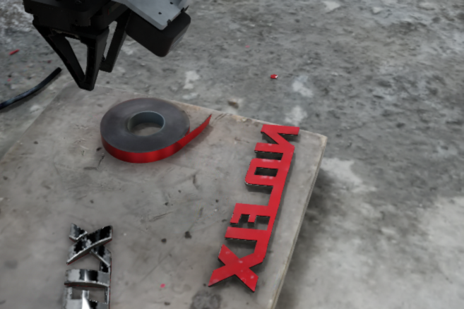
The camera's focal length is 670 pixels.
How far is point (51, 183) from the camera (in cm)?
62.0
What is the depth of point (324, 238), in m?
0.628
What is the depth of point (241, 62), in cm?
84.7
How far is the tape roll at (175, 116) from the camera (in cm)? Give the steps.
Actual size ≈ 10.1 cm
Edge pixels: (100, 130), (202, 130)
Apparent size = 202 - 100 = 102 px
Depth = focal length · actual size / apparent size = 670 · 10.1 / 102 = 66.3 cm
